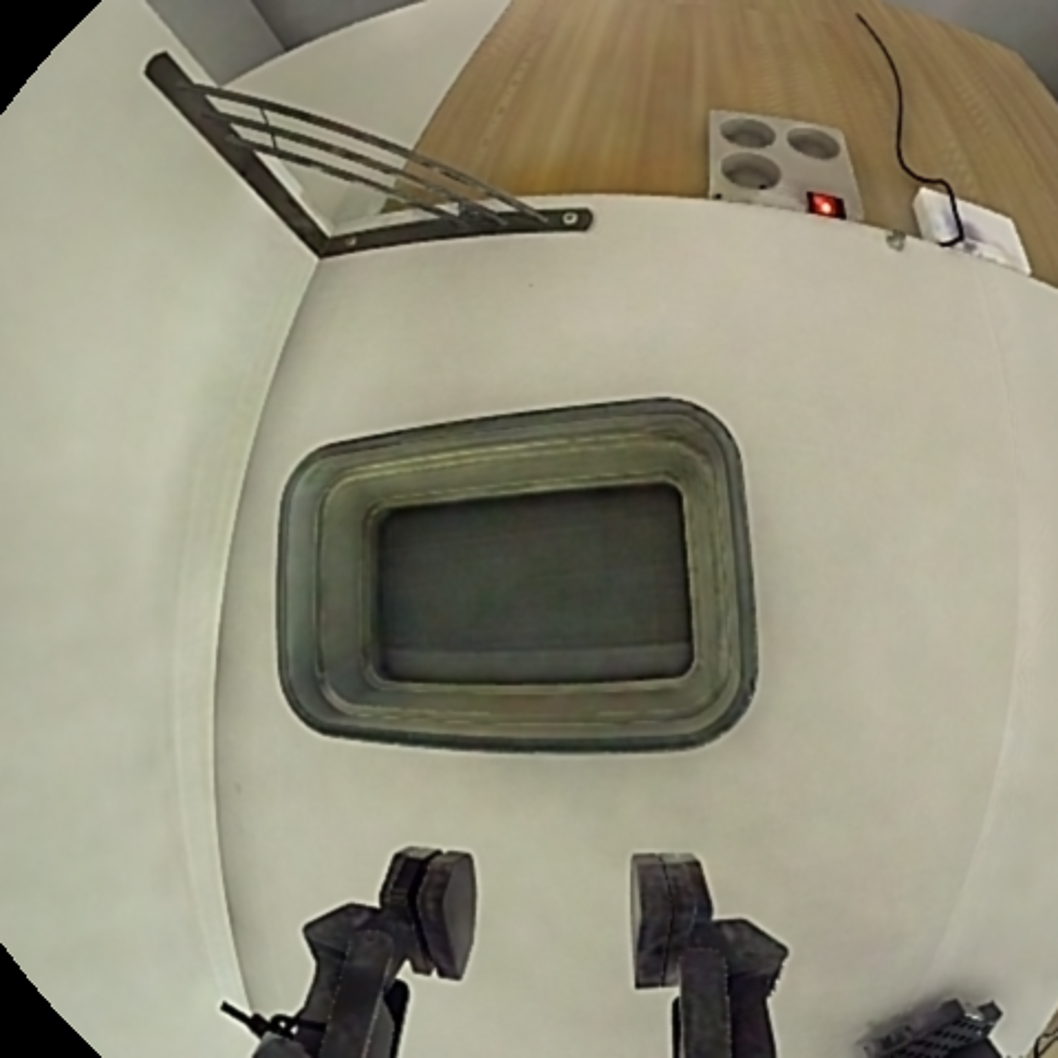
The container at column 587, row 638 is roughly 109 mm across.
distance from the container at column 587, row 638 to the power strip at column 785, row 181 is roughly 281 mm
